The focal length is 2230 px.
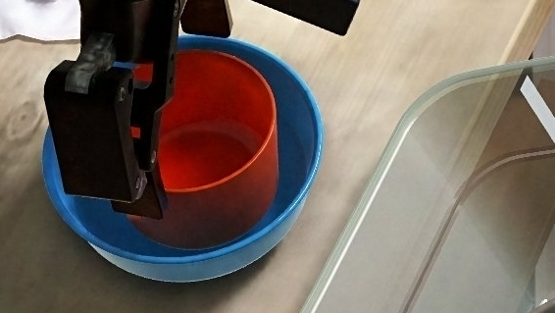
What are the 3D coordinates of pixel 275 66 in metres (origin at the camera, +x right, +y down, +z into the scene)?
(-0.001, -0.038, 0.933)

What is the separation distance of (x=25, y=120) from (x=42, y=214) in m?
0.053

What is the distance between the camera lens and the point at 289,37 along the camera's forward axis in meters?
0.993

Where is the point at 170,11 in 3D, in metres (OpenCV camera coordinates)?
(-0.039, -0.053, 0.810)

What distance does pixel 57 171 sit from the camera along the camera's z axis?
36.19 inches

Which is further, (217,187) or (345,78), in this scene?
(345,78)

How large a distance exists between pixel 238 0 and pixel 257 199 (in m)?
0.135

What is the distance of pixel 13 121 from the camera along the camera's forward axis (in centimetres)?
98.1

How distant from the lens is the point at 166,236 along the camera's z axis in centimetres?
91.1

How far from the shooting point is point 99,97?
30.50 inches

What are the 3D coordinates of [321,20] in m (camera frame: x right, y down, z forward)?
(0.014, -0.044, 0.724)

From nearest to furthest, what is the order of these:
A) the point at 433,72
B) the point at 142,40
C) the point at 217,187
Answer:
the point at 142,40 < the point at 217,187 < the point at 433,72

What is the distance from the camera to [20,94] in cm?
99.0

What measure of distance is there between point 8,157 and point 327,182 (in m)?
0.141

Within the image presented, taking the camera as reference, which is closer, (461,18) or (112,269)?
(112,269)

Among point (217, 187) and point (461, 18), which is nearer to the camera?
point (217, 187)

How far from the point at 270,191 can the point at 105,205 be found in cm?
7.4

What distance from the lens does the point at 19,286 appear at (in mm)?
928

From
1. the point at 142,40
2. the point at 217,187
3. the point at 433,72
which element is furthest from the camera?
the point at 433,72

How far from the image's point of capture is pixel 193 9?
0.907m

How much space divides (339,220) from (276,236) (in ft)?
0.136

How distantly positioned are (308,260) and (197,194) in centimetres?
6.6

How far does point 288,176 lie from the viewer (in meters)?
0.937
